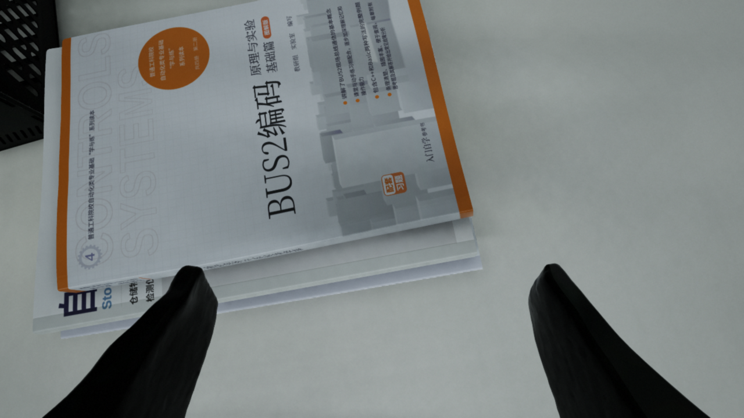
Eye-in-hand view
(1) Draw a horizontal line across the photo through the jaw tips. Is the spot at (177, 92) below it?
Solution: No.
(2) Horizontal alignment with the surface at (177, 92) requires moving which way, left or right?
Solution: It's left for the surface at (177, 92).
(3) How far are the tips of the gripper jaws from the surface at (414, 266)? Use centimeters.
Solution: 12.9 cm from the fingertips.
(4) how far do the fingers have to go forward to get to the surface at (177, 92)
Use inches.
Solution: That'd be 6.9 in.
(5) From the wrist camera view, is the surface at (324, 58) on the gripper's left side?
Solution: Yes
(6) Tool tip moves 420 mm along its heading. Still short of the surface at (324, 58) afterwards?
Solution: No
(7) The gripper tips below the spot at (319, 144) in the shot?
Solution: Yes.
